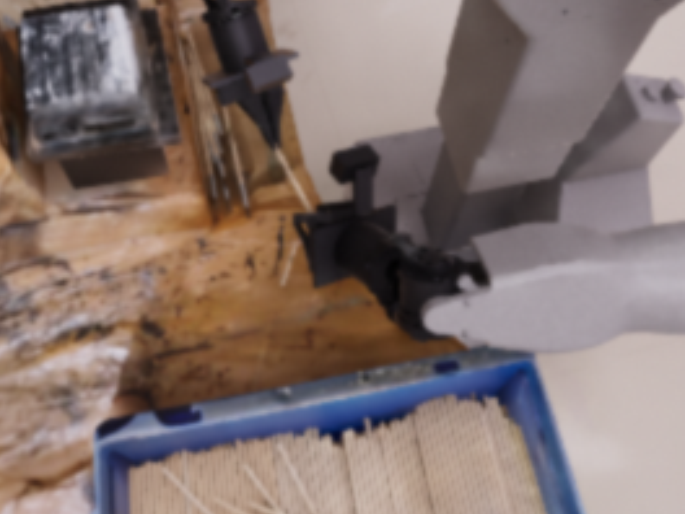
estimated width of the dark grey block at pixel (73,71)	15.3 cm
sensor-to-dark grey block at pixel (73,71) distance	73.7 cm
